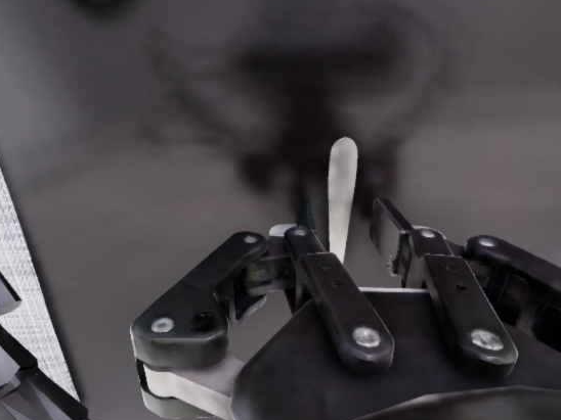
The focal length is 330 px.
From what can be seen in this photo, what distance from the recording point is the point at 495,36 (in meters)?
0.15

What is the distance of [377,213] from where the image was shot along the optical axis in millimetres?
163

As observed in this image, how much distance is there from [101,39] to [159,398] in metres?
0.15

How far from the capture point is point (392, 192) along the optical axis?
178 millimetres

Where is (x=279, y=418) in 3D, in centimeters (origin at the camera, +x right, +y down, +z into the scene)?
(0.0, 3.9, 6.2)

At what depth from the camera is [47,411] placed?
0.06 meters

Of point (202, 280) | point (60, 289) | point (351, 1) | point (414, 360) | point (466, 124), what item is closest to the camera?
point (414, 360)

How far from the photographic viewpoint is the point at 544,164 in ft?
0.57

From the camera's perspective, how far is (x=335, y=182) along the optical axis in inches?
6.67

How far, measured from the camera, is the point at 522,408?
0.04m

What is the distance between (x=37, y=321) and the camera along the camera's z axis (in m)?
0.20

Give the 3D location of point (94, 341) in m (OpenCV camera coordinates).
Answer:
(-0.125, 0.088, 0.216)

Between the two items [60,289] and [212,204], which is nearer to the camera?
[212,204]

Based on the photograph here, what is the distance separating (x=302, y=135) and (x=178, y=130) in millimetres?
62

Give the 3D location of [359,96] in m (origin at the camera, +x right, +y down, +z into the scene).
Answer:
(0.037, -0.054, 0.159)

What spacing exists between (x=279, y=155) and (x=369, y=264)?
3.24 inches

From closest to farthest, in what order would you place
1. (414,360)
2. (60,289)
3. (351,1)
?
1. (414,360)
2. (351,1)
3. (60,289)

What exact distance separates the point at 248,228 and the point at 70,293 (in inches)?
4.80

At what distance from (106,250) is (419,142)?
0.593 feet

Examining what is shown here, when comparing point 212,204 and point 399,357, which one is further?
point 212,204

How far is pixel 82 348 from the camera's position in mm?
219

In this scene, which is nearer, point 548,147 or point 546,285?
point 546,285

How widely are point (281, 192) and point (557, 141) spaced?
0.450 feet
